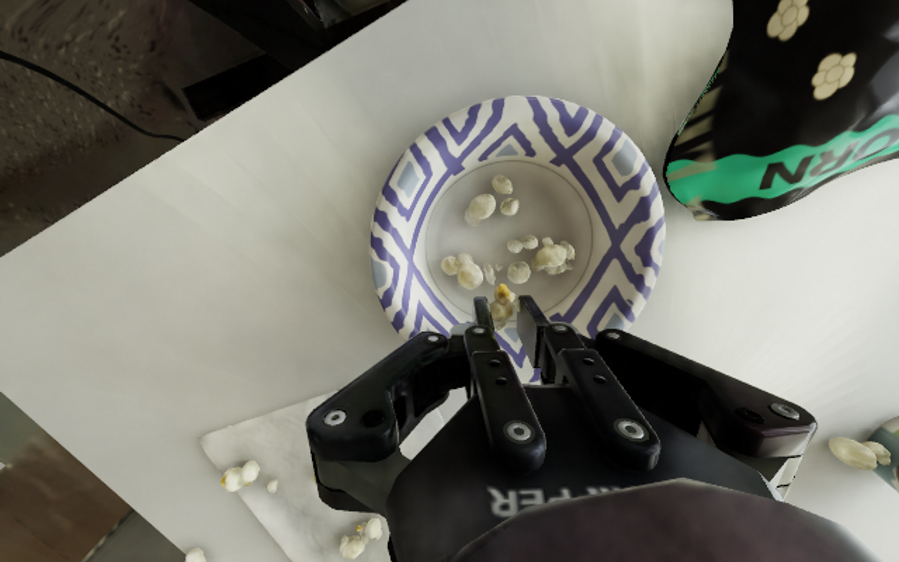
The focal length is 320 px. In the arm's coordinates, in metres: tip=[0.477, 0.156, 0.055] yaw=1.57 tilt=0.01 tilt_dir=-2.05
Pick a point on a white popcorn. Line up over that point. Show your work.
White popcorn: at (246, 475)
Where the gripper would land: (493, 292)
Gap right in the image ≈ -0.180 m
Gap up in the image ≈ -0.138 m
Image right, in the arm's axes = (cos(yaw), sin(yaw)) = (cos(1.57), sin(1.57)) = (0.001, 1.000)
Image up, in the arm's axes = (-sin(yaw), cos(yaw)) = (-1.000, 0.001)
Move = gap right × image right + gap up × image up = -0.180 × (0.001, 1.000) + (-0.138) × (-1.000, 0.001) = (0.138, -0.180) m
New position = tip + move = (0.477, 0.156) + (0.138, -0.180) = (0.615, -0.024) m
Length of the move = √(0.138² + (-0.180)²) = 0.227 m
Lined up before moving (within 0.02 m)? 0.227 ≥ 0.02, so no
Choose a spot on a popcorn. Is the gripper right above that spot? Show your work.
Popcorn: at (486, 204)
Where the gripper would land: (493, 292)
Gap right in the image ≈ -0.007 m
Gap up in the image ≈ 0.056 m
Image right, in the arm's axes = (cos(yaw), sin(yaw)) = (cos(1.57), sin(1.57)) = (0.001, 1.000)
Image up, in the arm's axes = (-sin(yaw), cos(yaw)) = (-1.000, 0.001)
Move = gap right × image right + gap up × image up = -0.007 × (0.001, 1.000) + 0.056 × (-1.000, 0.001) = (-0.056, -0.007) m
New position = tip + move = (0.477, 0.156) + (-0.056, -0.007) = (0.421, 0.149) m
Length of the move = √((-0.056)² + (-0.007)²) = 0.056 m
Lined up (within 0.02 m)? 0.056 ≥ 0.02, so no
